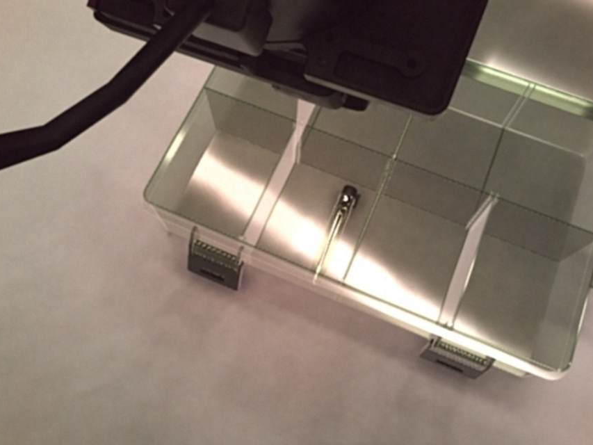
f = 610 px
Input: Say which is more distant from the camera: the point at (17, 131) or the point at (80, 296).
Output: point at (80, 296)
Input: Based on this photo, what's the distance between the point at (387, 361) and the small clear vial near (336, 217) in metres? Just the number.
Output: 0.072
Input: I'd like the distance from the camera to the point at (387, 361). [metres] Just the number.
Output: 0.281
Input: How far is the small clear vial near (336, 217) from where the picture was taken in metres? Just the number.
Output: 0.295
